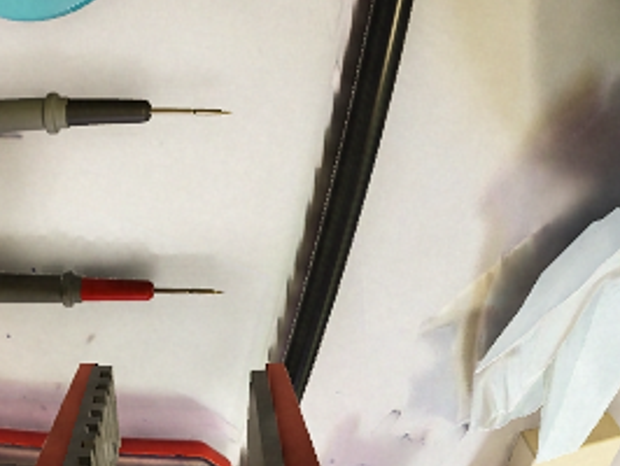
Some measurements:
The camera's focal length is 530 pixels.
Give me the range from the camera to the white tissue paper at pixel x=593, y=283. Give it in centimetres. Around 14.4 centimeters.
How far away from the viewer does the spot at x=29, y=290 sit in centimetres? 12.9 centimeters, roughly.
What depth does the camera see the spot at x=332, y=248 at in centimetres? It's 13.7 centimeters away.
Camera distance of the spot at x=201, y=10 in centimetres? About 11.8 centimeters from the camera.
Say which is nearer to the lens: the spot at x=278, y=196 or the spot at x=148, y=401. Closer: the spot at x=278, y=196
